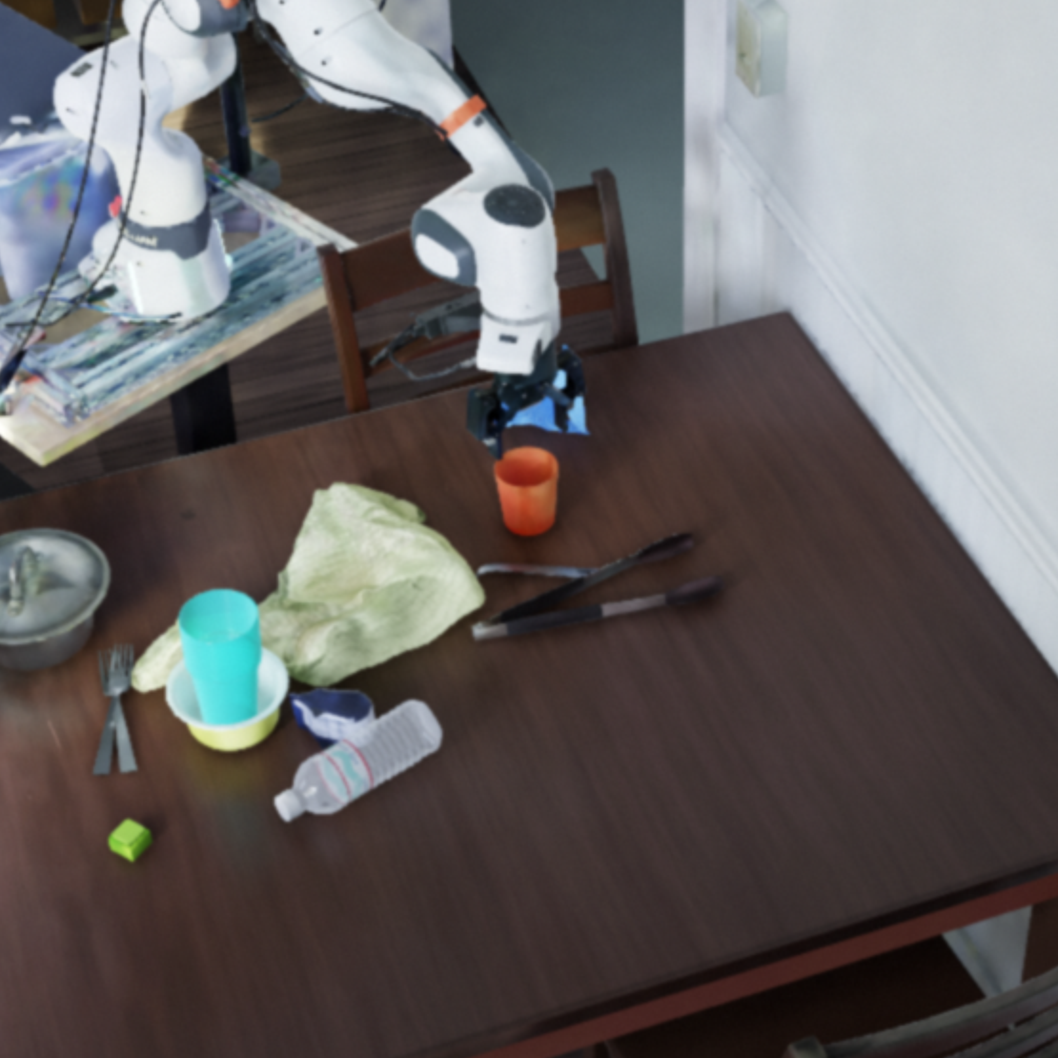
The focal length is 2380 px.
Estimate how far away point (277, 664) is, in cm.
266.7
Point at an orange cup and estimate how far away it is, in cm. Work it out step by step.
Pixel: (519, 477)
Edges: (526, 447), (526, 535)
Span in pixels = 535 − 447 = 88 px
True span ≈ 10.6 cm
Depth = focal length × true span ÷ span in pixels = 2380 × 10.6 ÷ 88 = 286.7 cm
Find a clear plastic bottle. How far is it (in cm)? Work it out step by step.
Pixel: (363, 763)
Edges: (297, 799), (434, 717)
Span in pixels = √((434 − 297)² + (799 − 717)²) = 160 px
True span ≈ 17.5 cm
Depth = focal length × true span ÷ span in pixels = 2380 × 17.5 ÷ 160 = 260.3 cm
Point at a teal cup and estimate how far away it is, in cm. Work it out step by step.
Pixel: (206, 635)
Edges: (183, 660), (262, 652)
Span in pixels = √((262 − 183)² + (660 − 652)²) = 79 px
True span ≈ 8.6 cm
Depth = focal length × true span ÷ span in pixels = 2380 × 8.6 ÷ 79 = 259.1 cm
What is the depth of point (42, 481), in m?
4.21
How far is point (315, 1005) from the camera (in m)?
2.37
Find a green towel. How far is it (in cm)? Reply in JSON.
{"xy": [340, 601], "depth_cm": 276.9}
